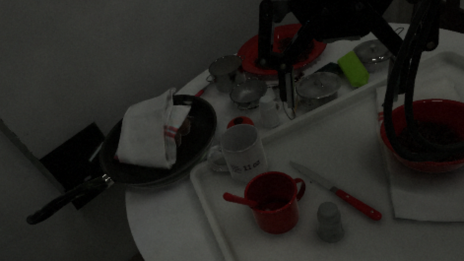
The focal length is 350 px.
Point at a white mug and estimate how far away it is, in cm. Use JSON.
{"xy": [251, 164], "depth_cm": 69.6}
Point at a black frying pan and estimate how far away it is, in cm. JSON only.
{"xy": [202, 130], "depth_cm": 90.4}
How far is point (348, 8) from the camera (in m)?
0.29
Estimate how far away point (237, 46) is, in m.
1.30
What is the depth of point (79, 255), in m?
1.33
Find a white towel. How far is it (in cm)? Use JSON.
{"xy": [154, 126], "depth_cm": 84.6}
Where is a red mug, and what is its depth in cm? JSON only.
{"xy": [278, 182], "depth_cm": 64.1}
